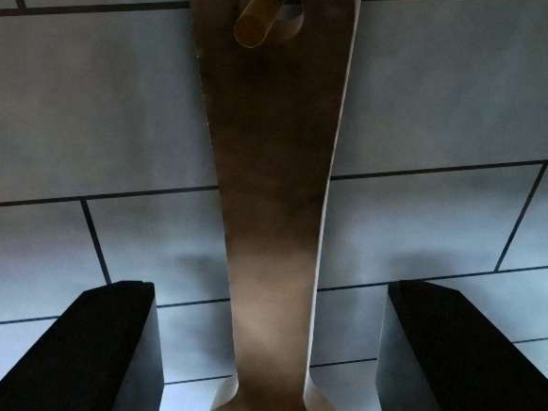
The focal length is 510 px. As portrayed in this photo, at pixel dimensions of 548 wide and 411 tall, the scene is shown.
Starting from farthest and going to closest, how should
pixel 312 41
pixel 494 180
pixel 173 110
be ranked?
pixel 494 180, pixel 173 110, pixel 312 41

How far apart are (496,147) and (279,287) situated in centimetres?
5.5

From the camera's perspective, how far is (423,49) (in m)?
0.090

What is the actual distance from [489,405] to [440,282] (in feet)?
0.250

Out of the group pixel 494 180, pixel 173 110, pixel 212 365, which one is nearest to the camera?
pixel 173 110

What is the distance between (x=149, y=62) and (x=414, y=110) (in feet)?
0.162

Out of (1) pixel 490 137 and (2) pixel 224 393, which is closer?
(1) pixel 490 137

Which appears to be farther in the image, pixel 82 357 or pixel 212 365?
pixel 212 365

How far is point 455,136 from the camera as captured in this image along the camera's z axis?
10.4 centimetres

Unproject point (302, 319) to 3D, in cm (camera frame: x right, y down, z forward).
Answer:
(0.5, 2.1, 9.4)

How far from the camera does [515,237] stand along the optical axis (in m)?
0.128

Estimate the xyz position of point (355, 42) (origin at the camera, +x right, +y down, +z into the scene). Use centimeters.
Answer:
(1.4, -2.8, 8.7)

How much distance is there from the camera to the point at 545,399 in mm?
64

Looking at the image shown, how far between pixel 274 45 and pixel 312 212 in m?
0.026

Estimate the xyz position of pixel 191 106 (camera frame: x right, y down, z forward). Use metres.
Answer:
(-0.015, -0.017, 0.091)

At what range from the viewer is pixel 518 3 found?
0.086 metres

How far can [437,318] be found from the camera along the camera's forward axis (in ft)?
0.260

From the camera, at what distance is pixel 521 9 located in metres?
0.087

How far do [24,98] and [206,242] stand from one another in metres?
0.047

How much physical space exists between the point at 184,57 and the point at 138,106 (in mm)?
13

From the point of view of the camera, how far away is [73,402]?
62 millimetres

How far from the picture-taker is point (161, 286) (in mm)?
122
